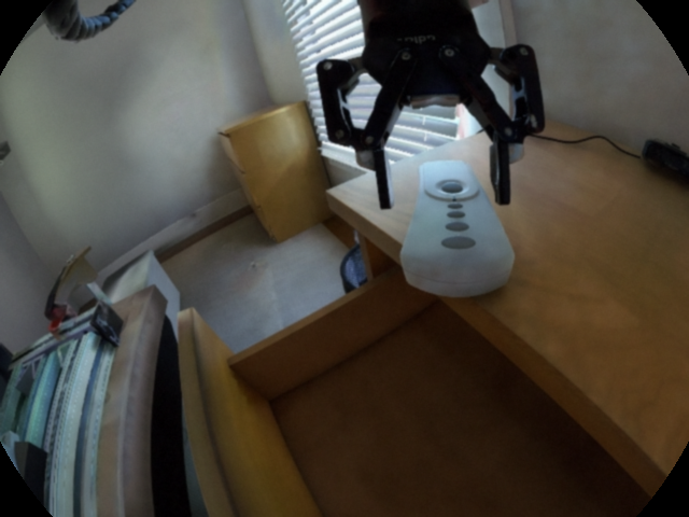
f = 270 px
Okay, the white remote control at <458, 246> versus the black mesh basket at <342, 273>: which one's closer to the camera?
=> It looks like the white remote control is nearer.
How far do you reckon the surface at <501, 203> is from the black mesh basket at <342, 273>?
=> ~0.554 meters
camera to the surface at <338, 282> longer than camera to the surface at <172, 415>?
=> Yes.
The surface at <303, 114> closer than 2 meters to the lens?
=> Yes.
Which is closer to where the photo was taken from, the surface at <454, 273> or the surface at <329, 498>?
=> Closer: the surface at <454, 273>
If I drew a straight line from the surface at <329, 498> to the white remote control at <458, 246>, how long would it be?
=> Just about 0.297 meters.
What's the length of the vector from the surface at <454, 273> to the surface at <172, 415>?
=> Straight line: 0.295 meters.
